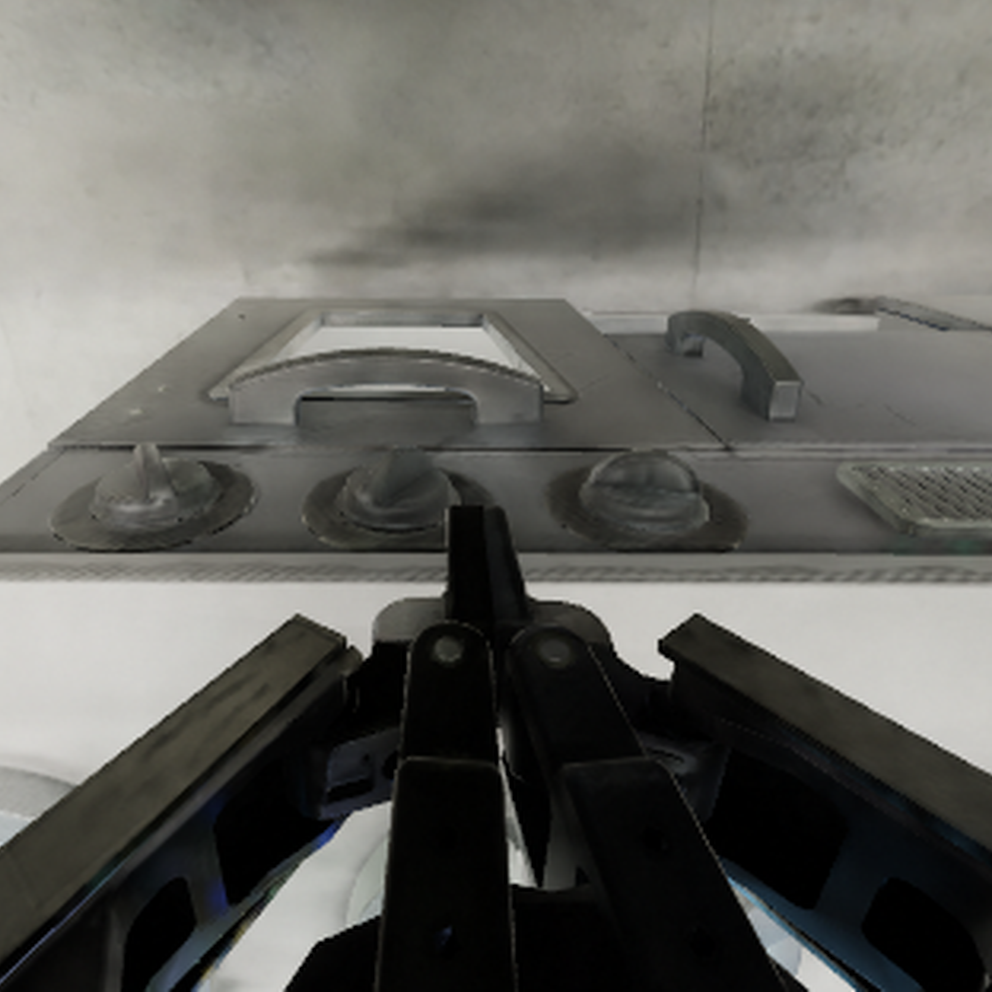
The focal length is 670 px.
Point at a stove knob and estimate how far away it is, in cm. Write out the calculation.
Location: (141, 491)
Edge pixels: (154, 442), (154, 527)
Size in the image = 527 − 442 = 85 px
Real size ≈ 2.6 cm
Depth = focal length × real size / size in the image = 670 × 2.6 / 85 = 20.5 cm
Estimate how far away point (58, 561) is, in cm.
17.0
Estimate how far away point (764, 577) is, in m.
0.16
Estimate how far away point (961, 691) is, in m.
0.17
